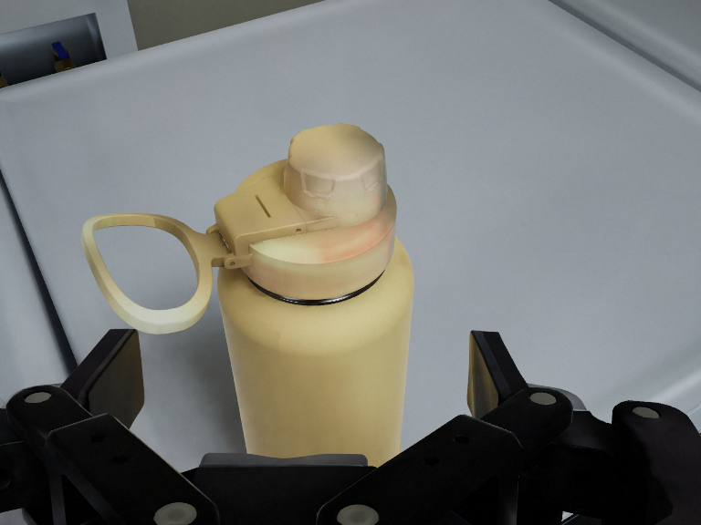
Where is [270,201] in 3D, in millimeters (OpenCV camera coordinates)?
(-32, -25, 295)

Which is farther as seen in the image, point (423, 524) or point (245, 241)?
point (245, 241)

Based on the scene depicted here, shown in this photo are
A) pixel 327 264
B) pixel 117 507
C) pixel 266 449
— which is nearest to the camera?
pixel 117 507

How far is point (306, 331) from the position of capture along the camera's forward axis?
0.987ft

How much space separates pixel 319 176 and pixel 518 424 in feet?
0.535

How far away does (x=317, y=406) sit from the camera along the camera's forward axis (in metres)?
0.332

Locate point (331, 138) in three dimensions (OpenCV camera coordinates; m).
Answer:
(-0.008, -0.050, 0.295)

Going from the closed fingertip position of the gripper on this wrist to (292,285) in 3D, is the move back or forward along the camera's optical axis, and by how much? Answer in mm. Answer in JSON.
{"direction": "forward", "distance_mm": 87}

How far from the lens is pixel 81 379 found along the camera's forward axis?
158 mm

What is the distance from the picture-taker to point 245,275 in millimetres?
316

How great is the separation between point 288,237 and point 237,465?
167 millimetres

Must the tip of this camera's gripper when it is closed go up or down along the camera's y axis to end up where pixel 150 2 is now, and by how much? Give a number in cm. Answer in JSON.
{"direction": "up", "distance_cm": 36.5}

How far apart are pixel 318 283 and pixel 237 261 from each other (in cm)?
3.3

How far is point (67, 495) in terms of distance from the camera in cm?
12.4

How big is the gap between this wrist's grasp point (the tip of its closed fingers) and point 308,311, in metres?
0.098

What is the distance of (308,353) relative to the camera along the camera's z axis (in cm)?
30.4

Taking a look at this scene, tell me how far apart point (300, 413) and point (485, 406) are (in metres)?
0.181

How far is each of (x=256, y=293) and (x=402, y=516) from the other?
0.697ft

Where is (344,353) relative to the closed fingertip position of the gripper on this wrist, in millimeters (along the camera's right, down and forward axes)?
(10, 15, 103)

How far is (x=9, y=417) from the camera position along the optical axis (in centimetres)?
14.2

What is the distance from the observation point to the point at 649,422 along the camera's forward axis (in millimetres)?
135

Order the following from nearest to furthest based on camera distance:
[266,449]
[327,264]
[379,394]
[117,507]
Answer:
[117,507] < [327,264] < [379,394] < [266,449]

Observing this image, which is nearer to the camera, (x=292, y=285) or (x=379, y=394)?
(x=292, y=285)

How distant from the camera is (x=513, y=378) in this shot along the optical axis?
16.0 cm

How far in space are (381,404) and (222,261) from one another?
11.4 centimetres

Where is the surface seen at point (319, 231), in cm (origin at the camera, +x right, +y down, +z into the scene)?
(-1.2, -1.2, 29.1)

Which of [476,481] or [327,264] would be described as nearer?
[476,481]
